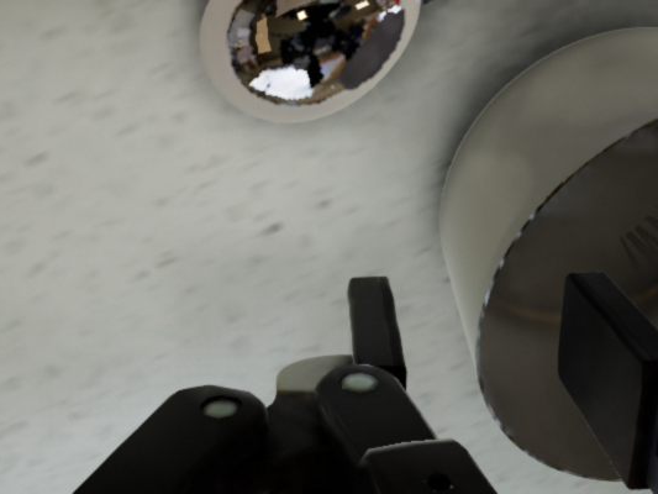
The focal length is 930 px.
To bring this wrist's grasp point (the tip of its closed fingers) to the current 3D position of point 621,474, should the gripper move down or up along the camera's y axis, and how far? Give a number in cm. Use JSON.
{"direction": "down", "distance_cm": 2.2}

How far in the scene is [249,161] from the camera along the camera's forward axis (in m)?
0.192

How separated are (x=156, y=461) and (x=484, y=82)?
4.54 inches

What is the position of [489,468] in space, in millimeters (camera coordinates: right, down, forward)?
(43, 60, 252)

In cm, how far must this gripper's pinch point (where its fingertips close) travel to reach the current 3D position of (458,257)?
1.6

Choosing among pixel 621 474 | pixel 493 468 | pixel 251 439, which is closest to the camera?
pixel 251 439

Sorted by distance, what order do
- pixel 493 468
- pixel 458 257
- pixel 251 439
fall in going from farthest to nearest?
pixel 493 468 > pixel 458 257 > pixel 251 439

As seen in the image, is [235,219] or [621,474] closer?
[621,474]

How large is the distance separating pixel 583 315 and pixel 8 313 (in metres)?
0.122

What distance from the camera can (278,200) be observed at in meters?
0.198

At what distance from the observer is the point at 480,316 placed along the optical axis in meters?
0.165

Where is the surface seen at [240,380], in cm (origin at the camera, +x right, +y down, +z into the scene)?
(-2.1, 3.2, 22.3)

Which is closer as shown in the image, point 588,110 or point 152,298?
point 588,110

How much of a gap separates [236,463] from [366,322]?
41 mm

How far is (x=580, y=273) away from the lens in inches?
6.50

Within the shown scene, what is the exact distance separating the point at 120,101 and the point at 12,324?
5.9cm

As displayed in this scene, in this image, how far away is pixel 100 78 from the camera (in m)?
0.178

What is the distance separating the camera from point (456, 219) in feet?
0.611

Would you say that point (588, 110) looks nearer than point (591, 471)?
Yes

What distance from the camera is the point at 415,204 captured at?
20.4 centimetres

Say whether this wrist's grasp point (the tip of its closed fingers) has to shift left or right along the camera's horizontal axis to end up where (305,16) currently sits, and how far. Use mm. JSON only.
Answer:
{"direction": "left", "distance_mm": 31}

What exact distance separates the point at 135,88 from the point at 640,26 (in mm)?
103

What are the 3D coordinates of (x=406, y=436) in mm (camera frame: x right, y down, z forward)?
(9, 23, 111)

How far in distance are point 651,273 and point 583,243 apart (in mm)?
21

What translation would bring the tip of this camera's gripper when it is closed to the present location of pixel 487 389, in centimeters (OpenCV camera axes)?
(0.4, 1.5, 1.1)

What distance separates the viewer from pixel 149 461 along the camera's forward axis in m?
0.107

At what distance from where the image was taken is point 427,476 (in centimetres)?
9.6
